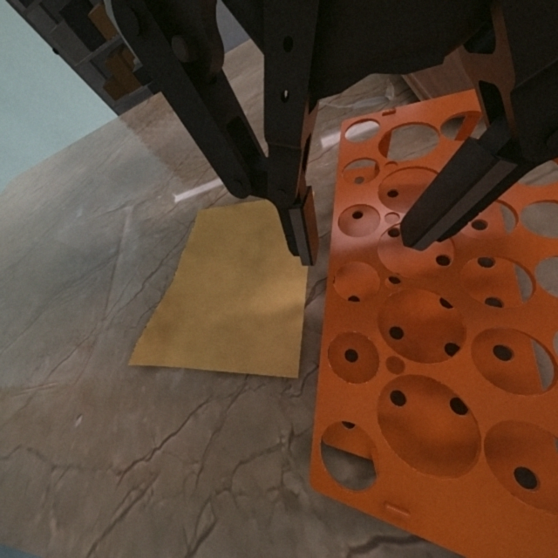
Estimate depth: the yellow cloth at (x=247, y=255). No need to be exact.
0.19 m.
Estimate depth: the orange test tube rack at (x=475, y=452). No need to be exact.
0.09 m.
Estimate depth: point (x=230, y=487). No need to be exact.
0.13 m.
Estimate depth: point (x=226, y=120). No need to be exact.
0.07 m.
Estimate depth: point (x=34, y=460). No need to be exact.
0.19 m.
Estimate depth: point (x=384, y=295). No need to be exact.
0.09 m.
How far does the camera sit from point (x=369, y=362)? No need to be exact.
0.12 m.
